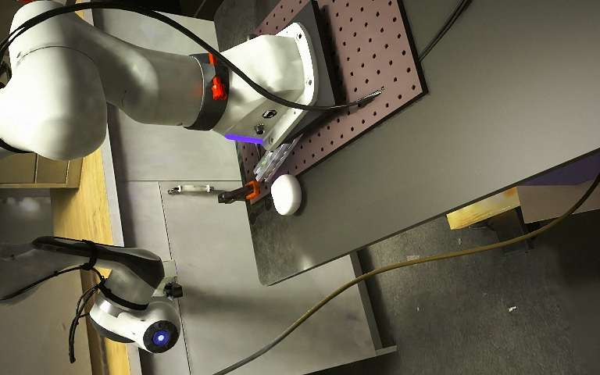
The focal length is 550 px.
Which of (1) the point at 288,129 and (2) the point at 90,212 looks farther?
(2) the point at 90,212

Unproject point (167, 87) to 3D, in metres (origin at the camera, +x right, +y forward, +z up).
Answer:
(-0.190, 0.791, 0.144)

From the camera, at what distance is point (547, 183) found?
43.33 inches

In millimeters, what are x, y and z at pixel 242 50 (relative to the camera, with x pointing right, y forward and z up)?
(-88, 841, 209)

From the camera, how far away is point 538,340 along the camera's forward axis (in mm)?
1414

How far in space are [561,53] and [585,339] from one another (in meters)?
1.001

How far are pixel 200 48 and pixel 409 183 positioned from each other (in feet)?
4.252

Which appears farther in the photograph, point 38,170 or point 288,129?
point 38,170

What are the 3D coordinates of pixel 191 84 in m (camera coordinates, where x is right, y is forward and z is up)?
(-0.160, 0.812, 0.152)

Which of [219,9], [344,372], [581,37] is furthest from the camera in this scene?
[344,372]

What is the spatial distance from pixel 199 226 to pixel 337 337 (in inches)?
21.39

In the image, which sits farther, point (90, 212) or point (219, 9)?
point (90, 212)

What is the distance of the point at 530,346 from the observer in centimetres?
143.4

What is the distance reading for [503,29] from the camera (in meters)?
0.611

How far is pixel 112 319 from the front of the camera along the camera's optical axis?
1071 mm

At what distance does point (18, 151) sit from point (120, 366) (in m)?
0.788

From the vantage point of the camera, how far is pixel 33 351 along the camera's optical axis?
4.430ft

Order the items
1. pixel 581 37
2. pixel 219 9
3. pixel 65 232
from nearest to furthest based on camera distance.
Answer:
pixel 581 37 < pixel 219 9 < pixel 65 232

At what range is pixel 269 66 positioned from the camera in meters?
0.817

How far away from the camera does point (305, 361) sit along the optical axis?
159.3 cm

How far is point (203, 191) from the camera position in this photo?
5.350 feet

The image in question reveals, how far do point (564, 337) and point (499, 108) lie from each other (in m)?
0.974

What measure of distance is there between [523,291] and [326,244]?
815 millimetres
